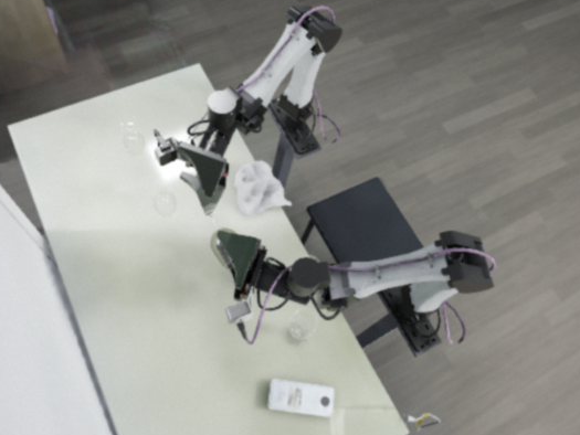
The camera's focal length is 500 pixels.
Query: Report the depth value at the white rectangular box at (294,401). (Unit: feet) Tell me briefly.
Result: Looks like 3.7 feet.
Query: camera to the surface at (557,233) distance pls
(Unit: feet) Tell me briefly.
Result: Maybe 7.7 feet.
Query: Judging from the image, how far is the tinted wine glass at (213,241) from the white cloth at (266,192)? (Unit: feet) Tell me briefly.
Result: Estimated: 1.4 feet.
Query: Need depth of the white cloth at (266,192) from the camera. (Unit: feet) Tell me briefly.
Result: Maybe 4.5 feet.
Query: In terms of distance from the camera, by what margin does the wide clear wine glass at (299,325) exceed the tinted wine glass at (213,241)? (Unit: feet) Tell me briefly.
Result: Just about 0.7 feet.
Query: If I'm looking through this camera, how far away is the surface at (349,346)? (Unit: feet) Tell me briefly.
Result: It's roughly 4.0 feet from the lens.
